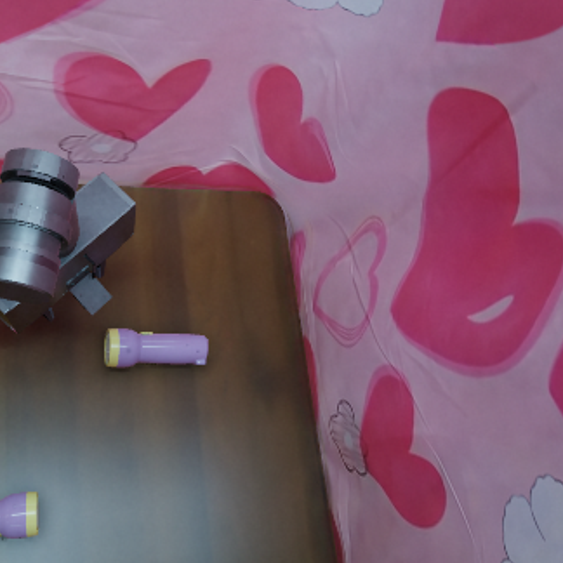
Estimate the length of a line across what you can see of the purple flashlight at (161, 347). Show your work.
Actual size: about 12.1 cm
Opposite edges: (104, 347), (208, 347)
Size in pixels = 208 - 104 = 104 px
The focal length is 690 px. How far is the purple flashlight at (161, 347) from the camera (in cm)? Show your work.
Distance = focal length * actual size / size in pixels = 690 * 12.1 / 104 = 80.3 cm
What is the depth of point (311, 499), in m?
0.842
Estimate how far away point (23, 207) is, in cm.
44.7
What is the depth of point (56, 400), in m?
0.782
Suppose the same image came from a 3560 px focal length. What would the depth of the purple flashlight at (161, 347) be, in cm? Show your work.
Distance = focal length * actual size / size in pixels = 3560 * 12.1 / 104 = 414.2 cm
